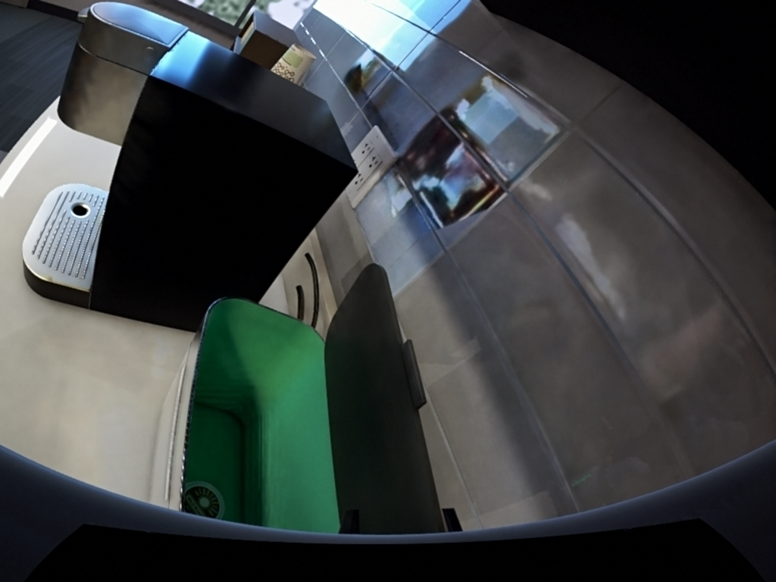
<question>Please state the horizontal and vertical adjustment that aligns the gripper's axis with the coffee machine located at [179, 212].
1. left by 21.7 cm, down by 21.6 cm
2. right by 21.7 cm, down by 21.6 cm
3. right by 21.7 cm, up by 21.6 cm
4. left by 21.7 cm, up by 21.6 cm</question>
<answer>4</answer>
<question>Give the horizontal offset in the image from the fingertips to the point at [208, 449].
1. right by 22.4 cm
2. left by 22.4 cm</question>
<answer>2</answer>
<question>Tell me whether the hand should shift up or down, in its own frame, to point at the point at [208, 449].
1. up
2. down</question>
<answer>2</answer>
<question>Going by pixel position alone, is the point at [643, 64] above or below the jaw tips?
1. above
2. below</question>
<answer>1</answer>
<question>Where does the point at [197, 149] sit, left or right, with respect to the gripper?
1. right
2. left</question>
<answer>2</answer>
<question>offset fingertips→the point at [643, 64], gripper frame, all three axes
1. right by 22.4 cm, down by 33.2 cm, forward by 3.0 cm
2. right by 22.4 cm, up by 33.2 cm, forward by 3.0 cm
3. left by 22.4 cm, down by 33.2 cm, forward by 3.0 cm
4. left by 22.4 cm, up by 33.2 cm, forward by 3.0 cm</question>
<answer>2</answer>
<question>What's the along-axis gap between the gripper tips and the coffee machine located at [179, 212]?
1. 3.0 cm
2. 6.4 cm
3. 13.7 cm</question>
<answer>3</answer>
